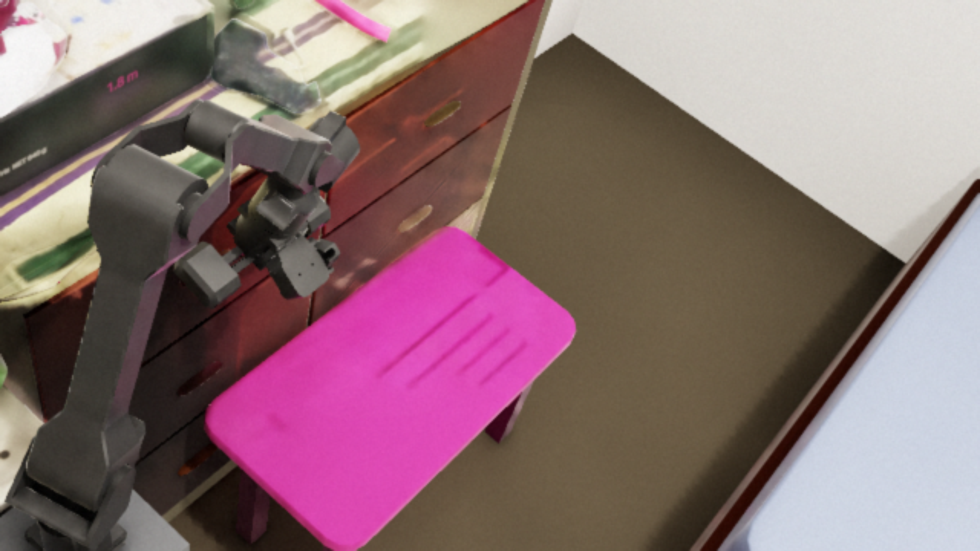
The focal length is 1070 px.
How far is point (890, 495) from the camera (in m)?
1.467
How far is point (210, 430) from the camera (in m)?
1.515
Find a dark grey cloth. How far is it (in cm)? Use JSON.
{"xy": [236, 40], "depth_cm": 126.4}
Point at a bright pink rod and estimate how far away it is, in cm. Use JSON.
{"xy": [365, 23], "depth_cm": 134.5}
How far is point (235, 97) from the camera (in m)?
1.246
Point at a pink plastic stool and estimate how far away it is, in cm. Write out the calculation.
Position in the image: (331, 387)
Opposite edges: (237, 512), (534, 284)
Size in pixels = √((534 − 237)² + (512 − 284)²) = 374 px
Real size ≈ 60.5 cm
Distance = focal length × real size / size in pixels = 1070 × 60.5 / 374 = 173.1 cm
